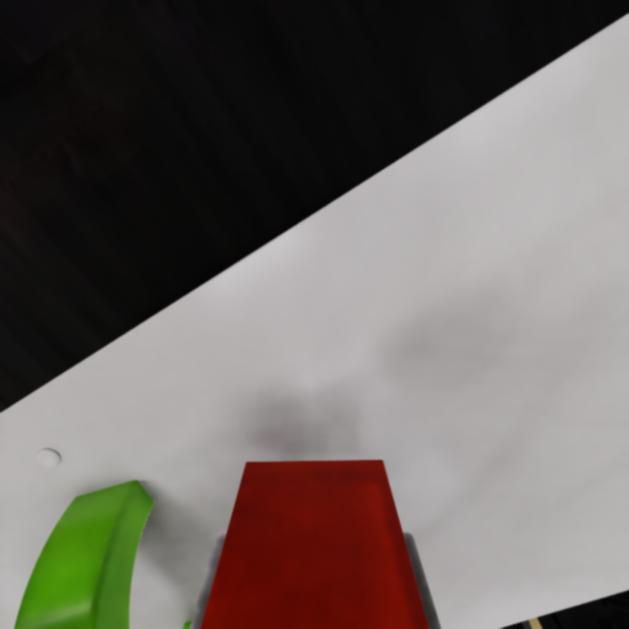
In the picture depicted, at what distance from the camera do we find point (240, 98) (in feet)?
2.83

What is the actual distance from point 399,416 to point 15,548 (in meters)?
0.24

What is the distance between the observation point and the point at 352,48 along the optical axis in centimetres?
82.0

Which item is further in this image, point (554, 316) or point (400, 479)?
point (400, 479)

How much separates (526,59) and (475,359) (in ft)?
3.76

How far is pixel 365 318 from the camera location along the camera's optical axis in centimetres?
12.4

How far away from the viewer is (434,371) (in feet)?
0.43

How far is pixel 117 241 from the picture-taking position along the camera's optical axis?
1006 mm

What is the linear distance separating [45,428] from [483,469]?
0.732 feet

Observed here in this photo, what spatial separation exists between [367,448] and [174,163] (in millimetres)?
1058

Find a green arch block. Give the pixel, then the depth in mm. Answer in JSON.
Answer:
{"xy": [84, 586], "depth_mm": 123}

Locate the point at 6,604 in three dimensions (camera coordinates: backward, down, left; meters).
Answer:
(-0.196, 0.195, 0.207)

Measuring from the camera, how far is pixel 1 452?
0.15 m

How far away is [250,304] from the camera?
122 mm

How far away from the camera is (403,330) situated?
4.94 inches

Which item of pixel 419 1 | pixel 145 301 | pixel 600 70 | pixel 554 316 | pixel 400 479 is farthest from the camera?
pixel 145 301

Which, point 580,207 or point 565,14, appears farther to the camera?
point 565,14

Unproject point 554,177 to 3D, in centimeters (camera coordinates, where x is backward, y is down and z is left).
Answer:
(-10.5, -4.9, -8.6)
